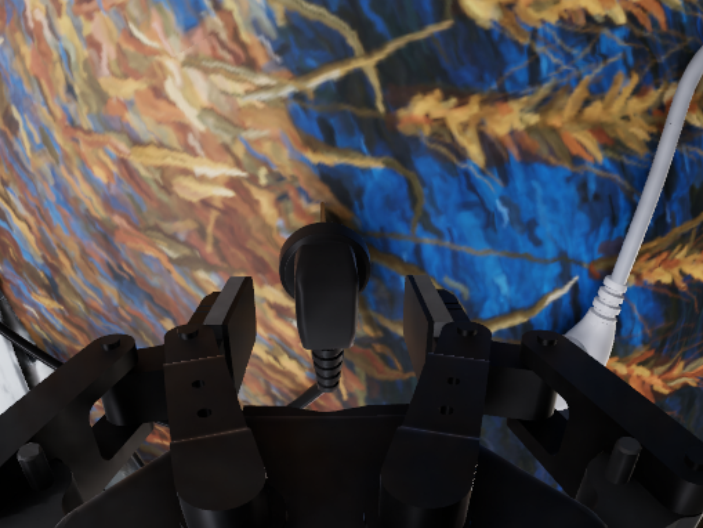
Between the surface at x=674, y=35 and the surface at x=604, y=286, the one that lies farther from the camera is the surface at x=604, y=286.
The light grey power cable near x=684, y=89 appears at a camera distance of 6 inches.
The surface at x=113, y=315 sits 8 inches from the camera.
In this image, the depth of the black power cord plug near x=328, y=286 is roughly 6 inches.
The camera sees the surface at x=508, y=252 at a depth of 7 inches.
The segment joining the black power cord plug near x=328, y=286 and the light grey power cable near x=684, y=89 has a length of 6 inches.
